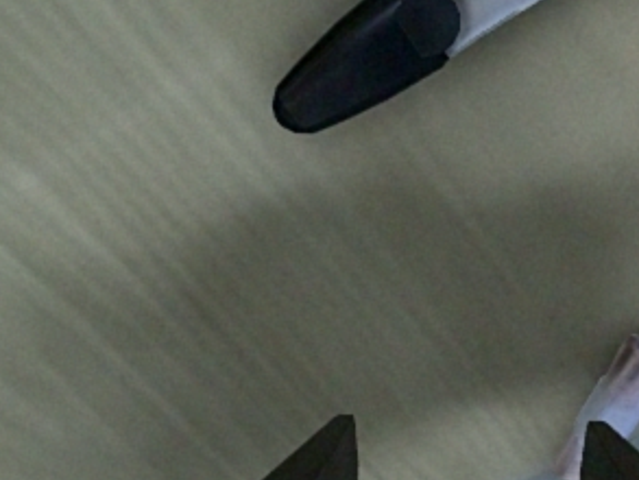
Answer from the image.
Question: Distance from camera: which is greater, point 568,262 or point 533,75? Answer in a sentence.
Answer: Point 568,262 sits farther back.

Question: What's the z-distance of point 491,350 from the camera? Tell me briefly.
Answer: Roughly 195 millimetres.

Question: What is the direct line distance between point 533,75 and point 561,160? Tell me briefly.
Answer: 23 millimetres or so.

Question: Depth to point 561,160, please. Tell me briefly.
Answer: Around 161 millimetres.

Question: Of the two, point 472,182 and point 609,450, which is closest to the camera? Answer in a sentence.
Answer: The closer one is point 609,450.

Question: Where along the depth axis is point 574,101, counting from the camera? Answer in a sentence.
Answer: I'd say 153 millimetres.

